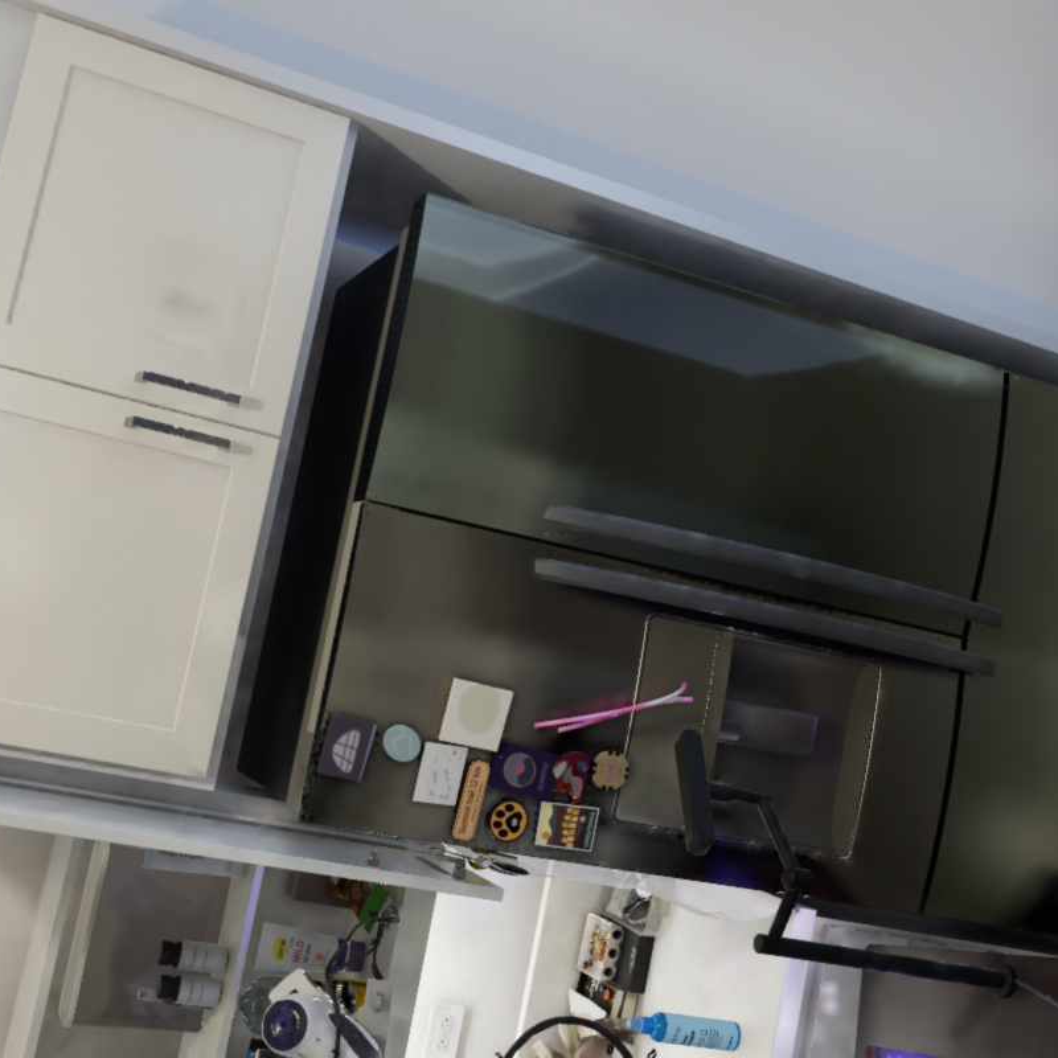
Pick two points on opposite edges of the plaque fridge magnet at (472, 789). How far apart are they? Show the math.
Actual size ~ 11.4 cm
Opposite edges: (460, 839), (480, 760)
Size in the image = sqrt((480 - 460)**2 + (839 - 760)**2) = 81 px
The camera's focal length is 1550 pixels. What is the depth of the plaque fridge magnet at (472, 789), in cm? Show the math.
Distance from the camera = focal length * actual size / size in the image = 1550 * 11.4 / 81 = 218.1 cm
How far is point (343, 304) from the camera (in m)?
2.783
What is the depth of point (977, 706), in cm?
250.9
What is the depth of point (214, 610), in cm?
218.4
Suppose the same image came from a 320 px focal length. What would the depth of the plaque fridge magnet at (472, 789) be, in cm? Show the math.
Distance from the camera = focal length * actual size / size in the image = 320 * 11.4 / 81 = 45.0 cm
